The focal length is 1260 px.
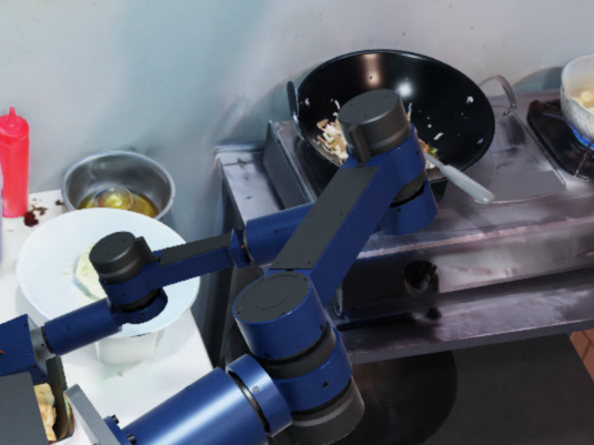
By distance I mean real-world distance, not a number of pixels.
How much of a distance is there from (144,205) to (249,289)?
906 millimetres

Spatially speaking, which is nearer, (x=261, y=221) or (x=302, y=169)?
(x=261, y=221)

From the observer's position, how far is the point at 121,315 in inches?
61.77

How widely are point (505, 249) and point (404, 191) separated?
2.095ft

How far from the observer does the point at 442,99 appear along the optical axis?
2.11 meters

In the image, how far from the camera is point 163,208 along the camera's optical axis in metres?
2.11

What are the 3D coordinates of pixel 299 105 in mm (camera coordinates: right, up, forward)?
(3, 187, 2029)

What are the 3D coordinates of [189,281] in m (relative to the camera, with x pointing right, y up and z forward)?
(-0.162, -0.089, 1.895)

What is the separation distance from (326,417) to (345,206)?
0.22m

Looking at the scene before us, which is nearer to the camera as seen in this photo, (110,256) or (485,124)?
(110,256)

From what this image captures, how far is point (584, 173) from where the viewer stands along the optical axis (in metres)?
2.15

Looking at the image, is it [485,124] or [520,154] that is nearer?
[485,124]

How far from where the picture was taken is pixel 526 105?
89.28 inches

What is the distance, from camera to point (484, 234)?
2010 mm

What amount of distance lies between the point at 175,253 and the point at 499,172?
2.527 ft

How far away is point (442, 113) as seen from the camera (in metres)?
2.10

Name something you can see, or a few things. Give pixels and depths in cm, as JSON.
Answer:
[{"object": "black wok", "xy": [442, 124], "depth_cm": 209.0}]

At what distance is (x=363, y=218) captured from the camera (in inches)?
52.93
